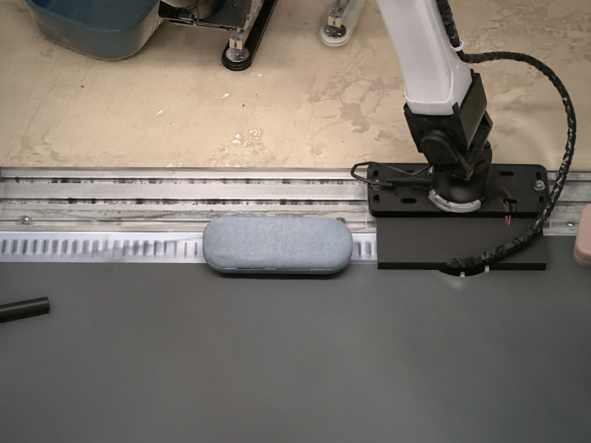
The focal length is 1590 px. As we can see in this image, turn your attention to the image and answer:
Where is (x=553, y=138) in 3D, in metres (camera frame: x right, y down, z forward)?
(0.297, -0.095, 1.835)

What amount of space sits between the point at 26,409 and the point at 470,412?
447 mm

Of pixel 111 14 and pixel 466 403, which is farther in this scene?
pixel 111 14

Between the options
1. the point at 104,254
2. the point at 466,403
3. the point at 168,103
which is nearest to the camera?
the point at 466,403

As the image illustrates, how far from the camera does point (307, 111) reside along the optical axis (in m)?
1.857

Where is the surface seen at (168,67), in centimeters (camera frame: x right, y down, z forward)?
(-15.1, -18.3, 189.8)

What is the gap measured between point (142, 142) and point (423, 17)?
0.419 metres

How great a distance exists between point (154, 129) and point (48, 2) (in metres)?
0.244

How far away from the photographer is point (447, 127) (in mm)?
1647

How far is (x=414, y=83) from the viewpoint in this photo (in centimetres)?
162.6

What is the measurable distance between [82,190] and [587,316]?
0.572 meters

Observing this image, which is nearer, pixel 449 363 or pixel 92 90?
pixel 449 363

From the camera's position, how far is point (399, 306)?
1690 mm

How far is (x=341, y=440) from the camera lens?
158.9cm

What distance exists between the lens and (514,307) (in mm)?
1689

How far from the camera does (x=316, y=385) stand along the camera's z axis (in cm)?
162.9

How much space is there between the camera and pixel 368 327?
1.672 m
